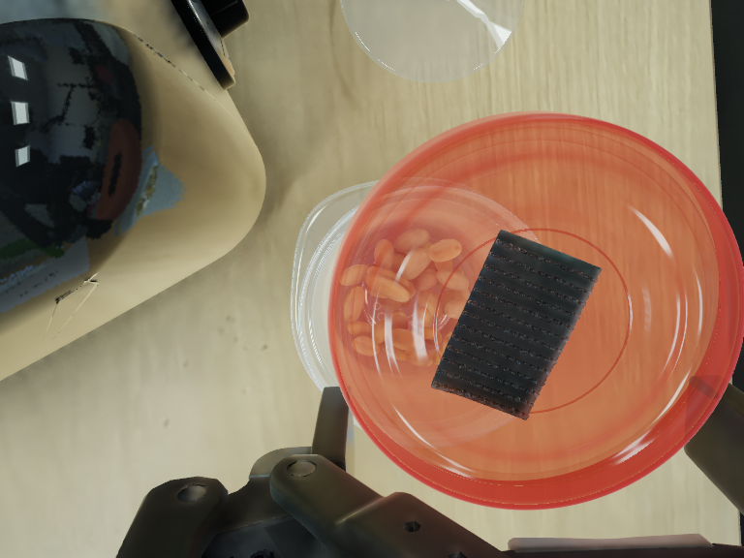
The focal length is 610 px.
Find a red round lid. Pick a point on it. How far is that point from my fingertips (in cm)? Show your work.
Where the fingertips would meet: at (508, 395), depth ≈ 16.8 cm
Red round lid: at (520, 373), depth ≈ 14.0 cm
Forward = object depth − fingertip depth = 14.0 − 16.8 = -2.8 cm
Right of the fingertips ≈ -0.3 cm
Down from the fingertips ≈ -1.0 cm
Total distance = √(forward² + right² + down²) = √((-2.8)² + (-0.3)² + (-1.0)²) = 3.0 cm
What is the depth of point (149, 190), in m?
0.111
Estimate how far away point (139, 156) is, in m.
0.104
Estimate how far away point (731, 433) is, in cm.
13.4
